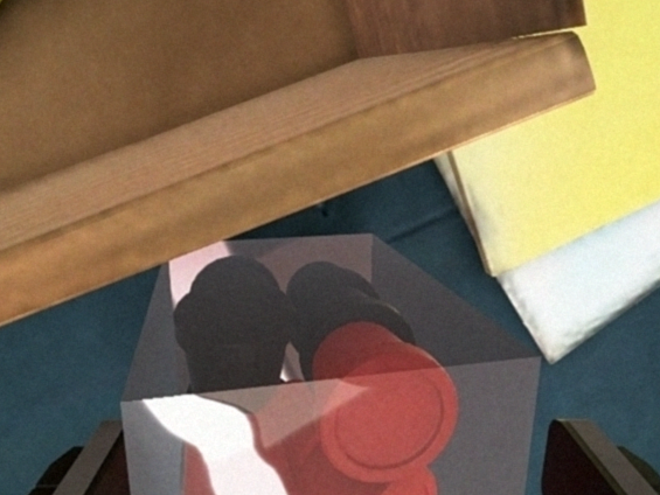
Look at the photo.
Of the two, the spot at pixel <134, 26> and the spot at pixel <217, 133>, the one nearest the camera is the spot at pixel <217, 133>.
From where the picture was taken, the spot at pixel <579, 412> is about 24.8 cm away.
The spot at pixel <529, 116> has a depth from the camera of 8.0 cm.
The range from the camera to the spot at pixel <640, 284> is 23.3 cm.
